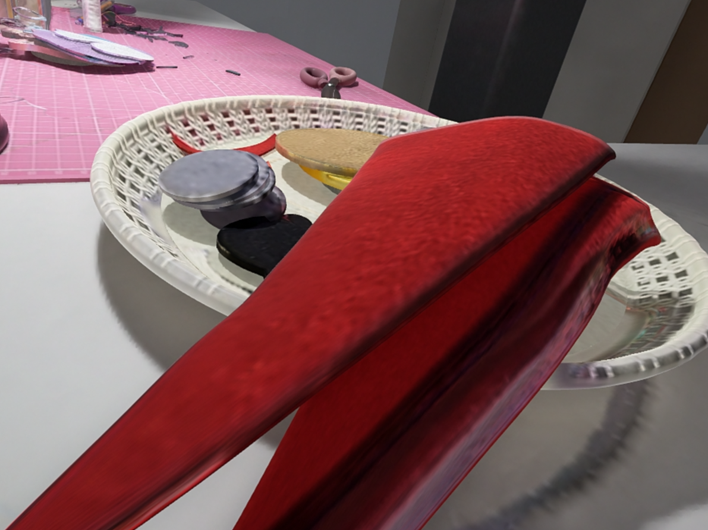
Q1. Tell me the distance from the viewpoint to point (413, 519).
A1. around 2.7 inches

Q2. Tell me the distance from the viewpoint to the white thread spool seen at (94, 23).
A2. around 20.0 inches

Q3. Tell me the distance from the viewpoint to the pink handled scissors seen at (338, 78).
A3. around 19.0 inches

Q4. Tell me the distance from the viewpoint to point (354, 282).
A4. around 3.5 inches

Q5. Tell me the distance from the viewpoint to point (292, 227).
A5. around 7.1 inches

